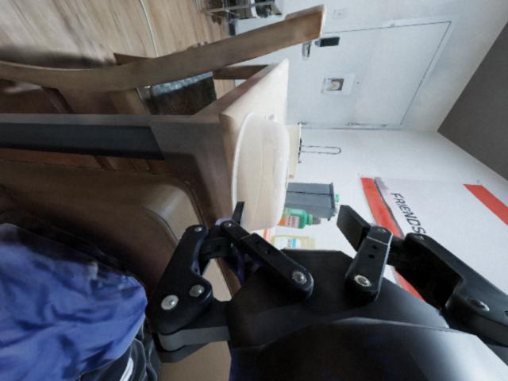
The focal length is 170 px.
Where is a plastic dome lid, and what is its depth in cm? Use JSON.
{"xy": [271, 179], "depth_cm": 21.1}
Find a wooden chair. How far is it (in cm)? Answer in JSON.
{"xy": [154, 91], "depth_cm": 45.0}
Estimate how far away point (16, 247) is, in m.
0.198
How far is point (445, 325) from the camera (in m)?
0.060
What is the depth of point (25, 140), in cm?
34.3
